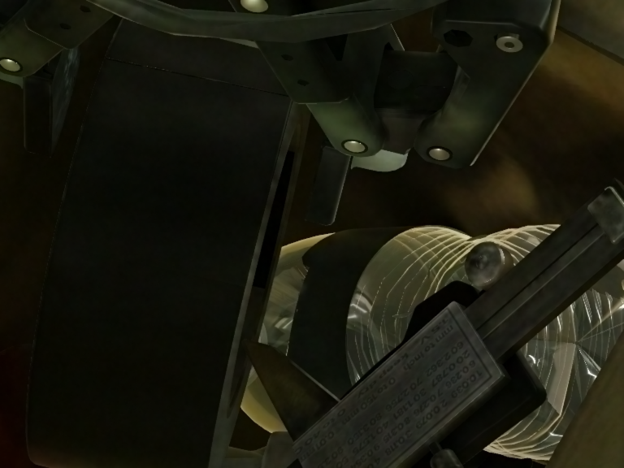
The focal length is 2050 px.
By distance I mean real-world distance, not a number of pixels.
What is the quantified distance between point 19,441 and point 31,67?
15.5 centimetres

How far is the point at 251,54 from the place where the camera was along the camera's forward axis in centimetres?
49.2

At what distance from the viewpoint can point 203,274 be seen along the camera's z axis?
469mm

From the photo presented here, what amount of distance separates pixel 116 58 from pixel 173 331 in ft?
0.220

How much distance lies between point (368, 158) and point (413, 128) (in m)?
0.018

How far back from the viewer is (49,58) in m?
0.436

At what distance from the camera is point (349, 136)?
0.436 metres

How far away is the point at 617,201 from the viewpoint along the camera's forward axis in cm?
46.7

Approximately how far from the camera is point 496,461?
634 mm

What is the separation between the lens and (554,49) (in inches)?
18.98

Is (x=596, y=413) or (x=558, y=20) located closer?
(x=596, y=413)

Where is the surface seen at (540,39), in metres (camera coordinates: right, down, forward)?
(0.044, -0.037, 0.390)

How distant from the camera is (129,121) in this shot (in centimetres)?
47.6

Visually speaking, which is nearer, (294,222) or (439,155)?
(439,155)

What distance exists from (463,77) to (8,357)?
0.199 meters

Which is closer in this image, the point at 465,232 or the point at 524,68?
the point at 524,68

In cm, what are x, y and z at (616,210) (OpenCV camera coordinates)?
(6.9, -0.5, 46.6)
